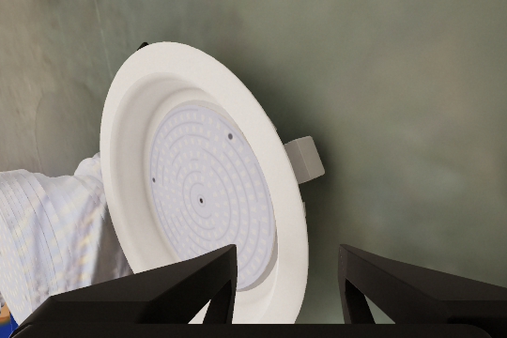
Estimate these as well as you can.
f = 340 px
**Question:** L/R offset to the white round led housing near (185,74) from the tips (millimeters)? Answer in JSON. Use signs: + is right.
**Answer:** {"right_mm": -46}

**Question:** From the wrist cam's point of view, where is point (253,193) relative to the gripper's aim, horizontally and vertically (millimeters)? Answer in JSON. Use signs: + is right and up.
**Answer:** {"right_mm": -17, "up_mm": 10}

**Question:** The led discs near (84,259) within 270 mm of the fingers' ends? Answer in JSON.
**Answer:** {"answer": true}

**Question:** How far across, left or right, is the led disc near (40,250) from the jaws (millimeters)? Answer in JSON. Positive means right.
**Answer:** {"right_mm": -146}

**Question:** On which side, left or right, of the fingers is point (37,259)? Answer in JSON.
**Answer:** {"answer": "left"}

